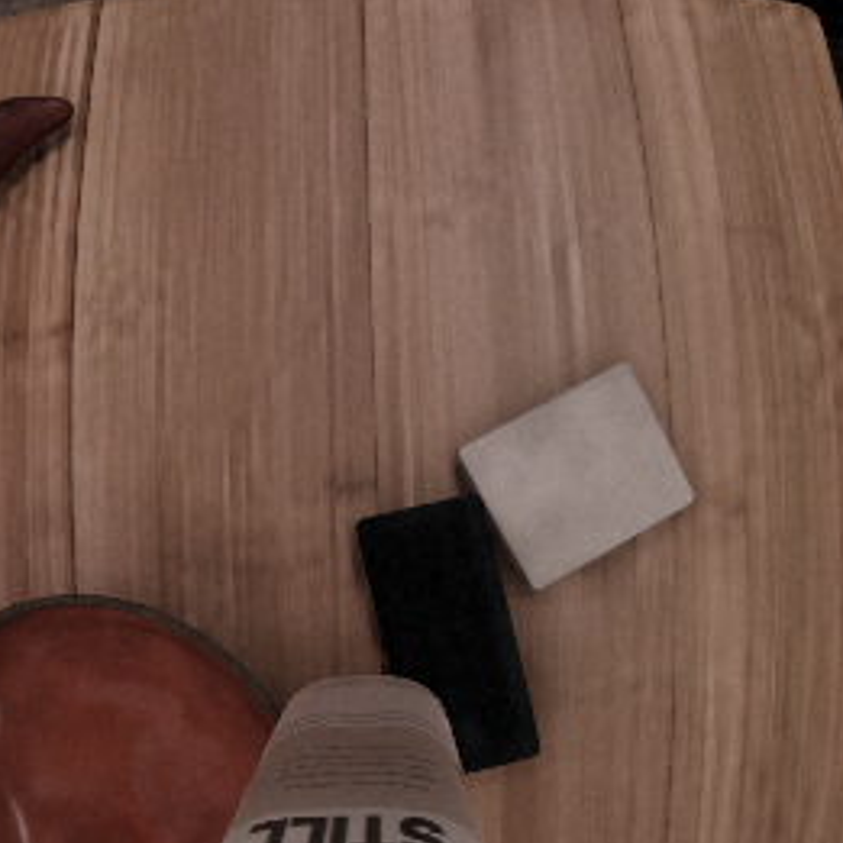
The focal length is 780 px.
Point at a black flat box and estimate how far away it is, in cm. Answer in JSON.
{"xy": [418, 576], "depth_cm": 35.1}
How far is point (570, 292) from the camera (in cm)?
38.0
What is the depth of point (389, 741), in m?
0.178
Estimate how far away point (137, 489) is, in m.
0.378
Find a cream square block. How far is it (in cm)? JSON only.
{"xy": [560, 492], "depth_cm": 35.8}
